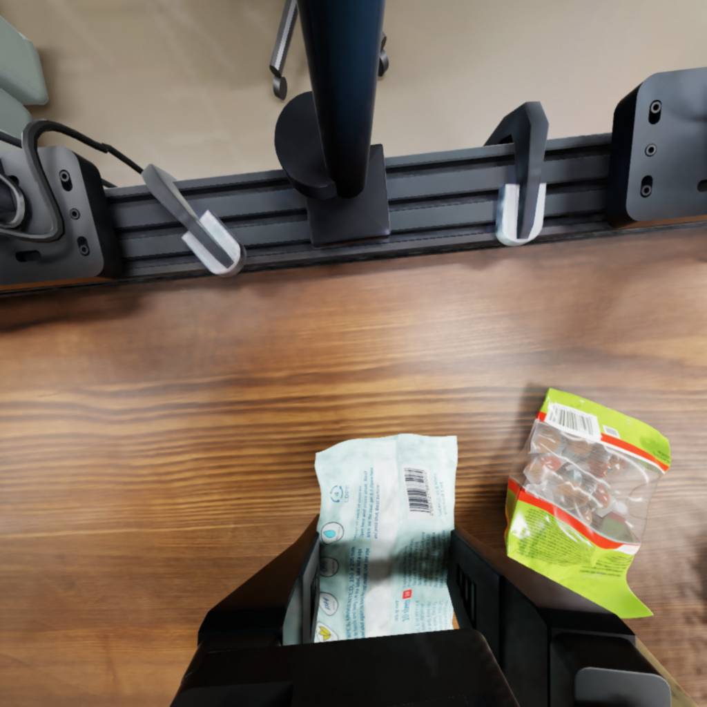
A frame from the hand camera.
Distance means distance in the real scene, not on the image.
Query: Kindly provide the distance between the spot at pixel (671, 367) and the spot at pixel (691, 516).
Result: 6.0 inches.
Query: I'm wondering how far the spot at pixel (285, 34) is from the spot at pixel (410, 627).
Result: 51.6 inches.
Query: Work out how far the spot at pixel (438, 286) is from the camera's viewpoint.
Result: 6.7 inches.
Query: Camera-to-spot at pixel (410, 627) range?
Result: 4.3 inches.
